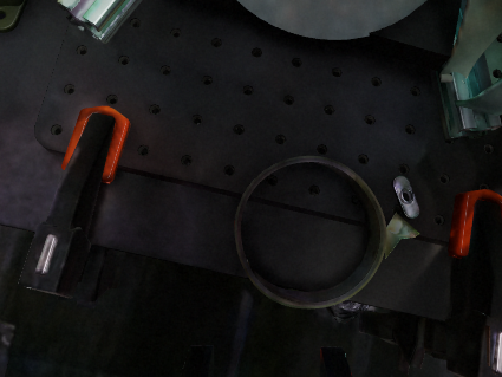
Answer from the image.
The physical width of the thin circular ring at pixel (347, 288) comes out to 83 mm.
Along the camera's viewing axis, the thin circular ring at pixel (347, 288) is 298 mm out.
